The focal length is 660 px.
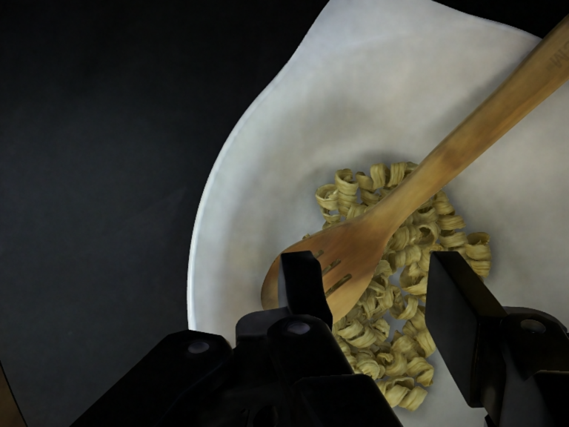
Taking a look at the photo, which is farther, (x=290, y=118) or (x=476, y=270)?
(x=476, y=270)

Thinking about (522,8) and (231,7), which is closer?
(231,7)

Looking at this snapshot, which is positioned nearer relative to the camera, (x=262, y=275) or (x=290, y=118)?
(x=290, y=118)

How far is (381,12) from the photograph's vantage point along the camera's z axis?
1.148ft

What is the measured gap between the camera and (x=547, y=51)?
0.345 metres

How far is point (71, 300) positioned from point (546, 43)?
346mm

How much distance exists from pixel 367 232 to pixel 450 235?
113 mm

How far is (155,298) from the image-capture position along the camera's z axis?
475 millimetres

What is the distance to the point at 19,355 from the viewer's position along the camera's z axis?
18.06 inches

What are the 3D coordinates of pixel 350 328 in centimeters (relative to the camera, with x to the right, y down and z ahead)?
(4.7, 8.1, 46.5)

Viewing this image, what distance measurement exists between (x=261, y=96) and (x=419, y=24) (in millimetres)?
98

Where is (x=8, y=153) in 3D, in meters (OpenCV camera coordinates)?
(-0.192, -0.042, 0.459)

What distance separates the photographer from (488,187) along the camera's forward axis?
1.544 feet

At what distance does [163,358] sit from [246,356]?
18 mm

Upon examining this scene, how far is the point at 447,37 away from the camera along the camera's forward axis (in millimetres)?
362

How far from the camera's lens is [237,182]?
1.219ft

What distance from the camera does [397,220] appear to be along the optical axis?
0.406m
